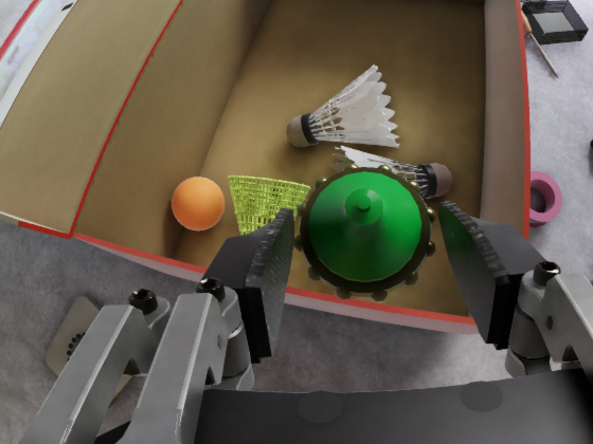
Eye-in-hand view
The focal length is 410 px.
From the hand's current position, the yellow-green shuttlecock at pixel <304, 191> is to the left.
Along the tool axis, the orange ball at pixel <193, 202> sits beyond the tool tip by 12 cm.
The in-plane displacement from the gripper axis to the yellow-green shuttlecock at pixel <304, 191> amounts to 3 cm left and 3 cm down.
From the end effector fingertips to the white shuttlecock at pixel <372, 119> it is 14 cm.
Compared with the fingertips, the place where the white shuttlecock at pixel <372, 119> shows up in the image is higher.
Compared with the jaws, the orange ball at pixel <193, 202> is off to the left.
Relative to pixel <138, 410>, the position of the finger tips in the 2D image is higher.
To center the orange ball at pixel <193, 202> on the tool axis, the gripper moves 11 cm left and 4 cm down.
